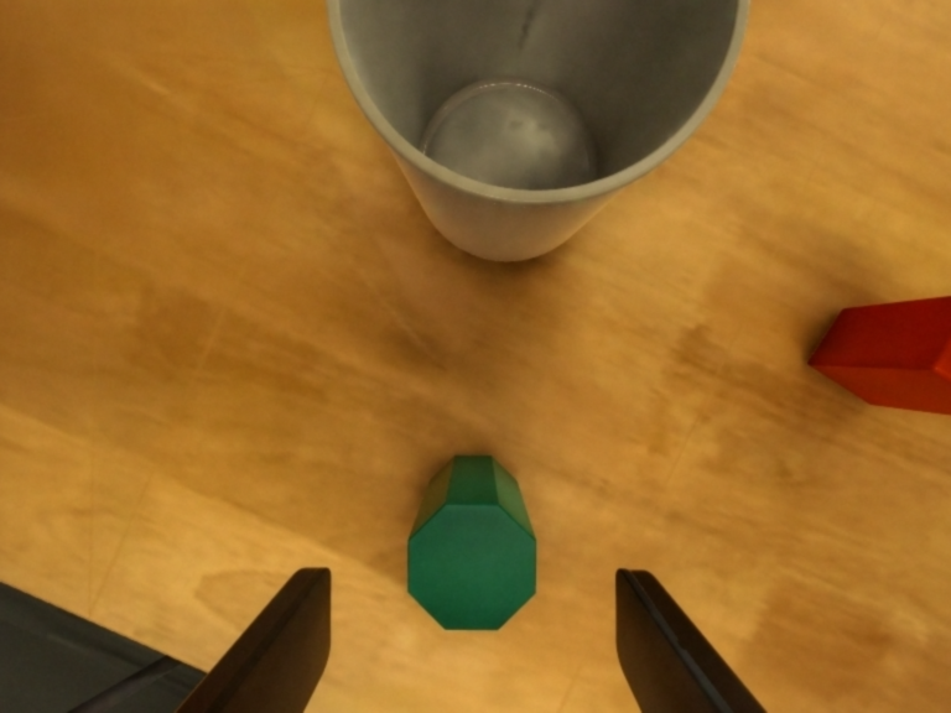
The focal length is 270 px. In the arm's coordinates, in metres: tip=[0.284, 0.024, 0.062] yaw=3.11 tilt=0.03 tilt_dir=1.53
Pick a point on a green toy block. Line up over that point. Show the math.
Green toy block: at (484, 511)
Going straight down, the gripper lands at: (473, 558)
Gap right in the picture ≈ 0.004 m
Gap up in the picture ≈ 0.014 m
Picture right, in the arm's axes = (cos(yaw), sin(yaw)) = (cos(3.11), sin(3.11)) = (-1.000, 0.032)
Picture up, in the arm's axes = (-sin(yaw), cos(yaw)) = (-0.032, -1.000)
Move = gap right * picture right + gap up * picture up = 0.004 * (-1.000, 0.032) + 0.014 * (-0.032, -1.000) = (-0.004, -0.014) m
Goal = tip + move = (0.284, 0.024) + (-0.004, -0.014) = (0.280, 0.010) m
Length of the move = sqrt((-0.004)^2 + (-0.014)^2) = 0.015 m
Already lined up (within 0.02 m)? 0.015 < 0.02, so yes
